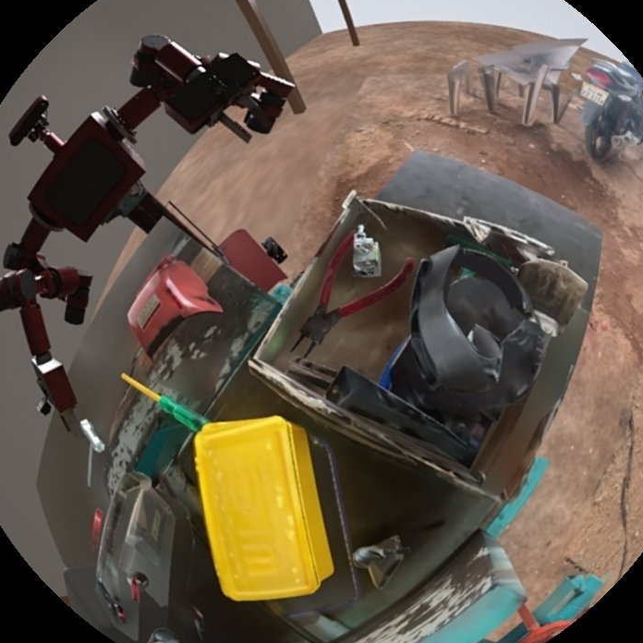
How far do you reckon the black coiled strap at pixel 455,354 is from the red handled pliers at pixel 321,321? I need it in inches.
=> 6.2 inches.
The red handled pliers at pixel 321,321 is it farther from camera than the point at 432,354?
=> Yes.
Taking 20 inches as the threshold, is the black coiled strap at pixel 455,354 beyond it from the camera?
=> No.
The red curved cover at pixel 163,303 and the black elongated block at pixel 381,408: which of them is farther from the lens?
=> The red curved cover.
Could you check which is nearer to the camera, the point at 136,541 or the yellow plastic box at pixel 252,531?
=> The yellow plastic box at pixel 252,531.
